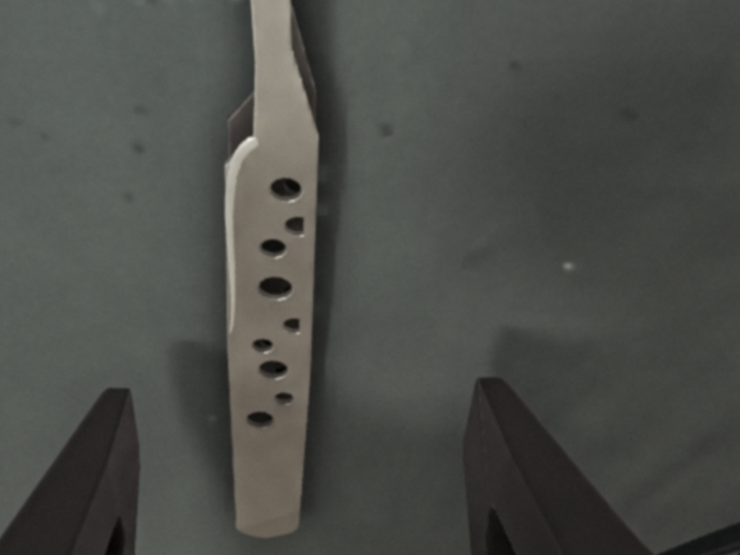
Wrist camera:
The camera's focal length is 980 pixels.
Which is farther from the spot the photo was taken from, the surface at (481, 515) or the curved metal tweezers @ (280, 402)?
The curved metal tweezers @ (280, 402).
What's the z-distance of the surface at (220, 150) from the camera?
About 11.2 cm.
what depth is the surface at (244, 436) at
About 13.9 cm.
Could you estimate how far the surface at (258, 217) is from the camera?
About 10.7 cm.
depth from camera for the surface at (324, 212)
About 12.0 cm.
